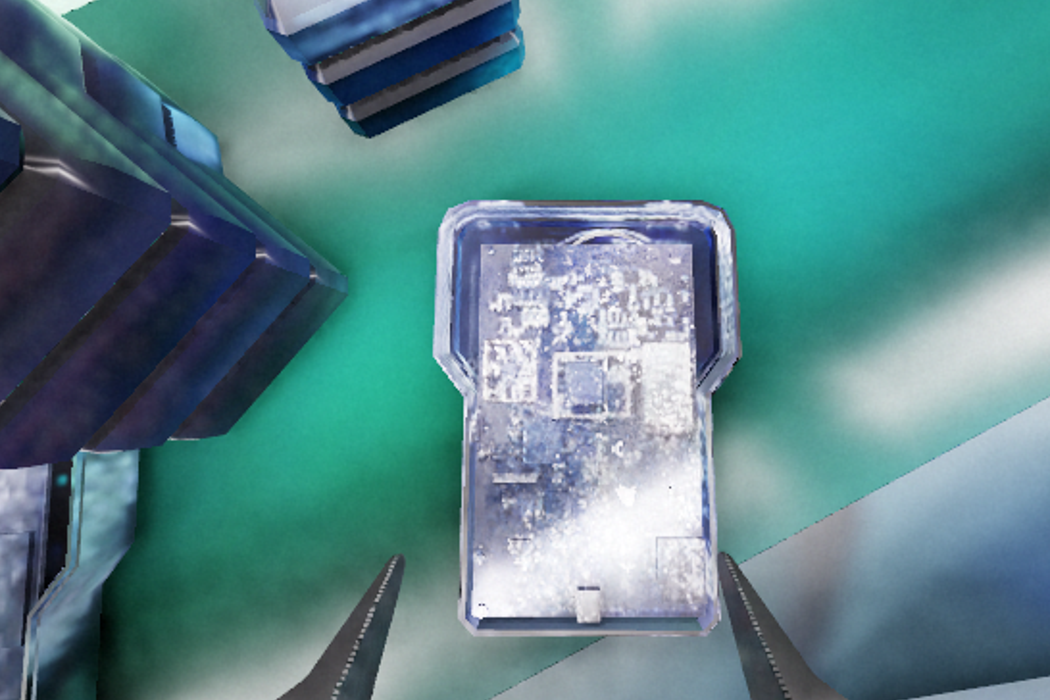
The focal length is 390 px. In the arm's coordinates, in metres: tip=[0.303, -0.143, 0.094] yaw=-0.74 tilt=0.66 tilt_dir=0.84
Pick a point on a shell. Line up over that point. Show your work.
Shell: at (375, 72)
Going straight down, the gripper lands at: (561, 516)
Error right in the image ≈ -0.066 m
Error up in the image ≈ 0.152 m
Image right, in the arm's axes = (cos(yaw), sin(yaw)) = (cos(-0.74), sin(-0.74)) = (0.738, -0.674)
Image up, in the arm's axes = (-sin(yaw), cos(yaw)) = (0.674, 0.738)
Move = error right × image right + error up × image up = -0.066 × (0.738, -0.674) + 0.152 × (0.674, 0.738) = (0.054, 0.157) m
New position = tip + move = (0.303, -0.143) + (0.054, 0.157) = (0.357, 0.014) m
Distance to move = √(0.054² + 0.157²) = 0.166 m
Already lined up (within 0.02 m)? 0.166 ≥ 0.02, so no
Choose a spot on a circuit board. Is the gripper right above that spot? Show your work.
Circuit board: at (649, 320)
Going straight down, the gripper lands at: (561, 516)
Error right in the image ≈ 0.031 m
Error up in the image ≈ 0.066 m
Image right, in the arm's axes = (cos(yaw), sin(yaw)) = (cos(-0.74), sin(-0.74)) = (0.738, -0.674)
Image up, in the arm's axes = (-sin(yaw), cos(yaw)) = (0.674, 0.738)
Move = error right × image right + error up × image up = 0.031 × (0.738, -0.674) + 0.066 × (0.674, 0.738) = (0.067, 0.028) m
New position = tip + move = (0.303, -0.143) + (0.067, 0.028) = (0.370, -0.115) m
Distance to move = √(0.067² + 0.028²) = 0.073 m
Lined up (within 0.02 m)? 0.073 ≥ 0.02, so no
